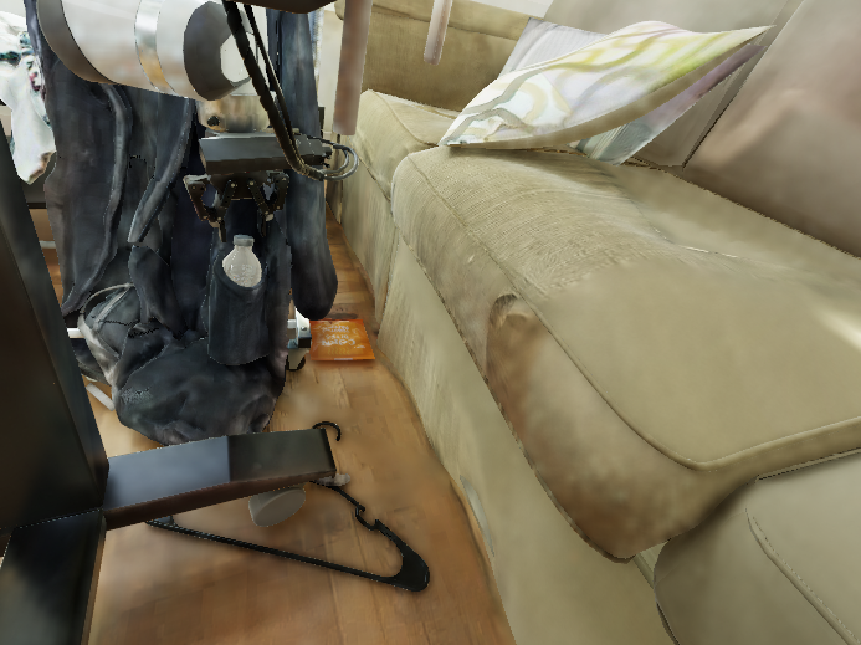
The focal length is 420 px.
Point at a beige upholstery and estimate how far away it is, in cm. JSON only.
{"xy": [718, 310], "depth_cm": 37.0}
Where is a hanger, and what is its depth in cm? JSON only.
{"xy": [415, 579], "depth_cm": 56.9}
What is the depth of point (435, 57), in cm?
27.3
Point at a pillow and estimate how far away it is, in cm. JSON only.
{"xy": [578, 102], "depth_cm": 60.4}
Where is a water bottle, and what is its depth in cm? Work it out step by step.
Pixel: (239, 270)
Edge pixels: (233, 249), (251, 286)
Apparent span = sqrt((251 - 233)^2 + (286 - 249)^2) = 41 px
Actual span ≈ 6.5 cm
Depth = focal length * actual span / apparent span = 420 * 6.5 / 41 = 66.6 cm
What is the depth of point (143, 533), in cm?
56.6
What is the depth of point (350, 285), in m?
1.147
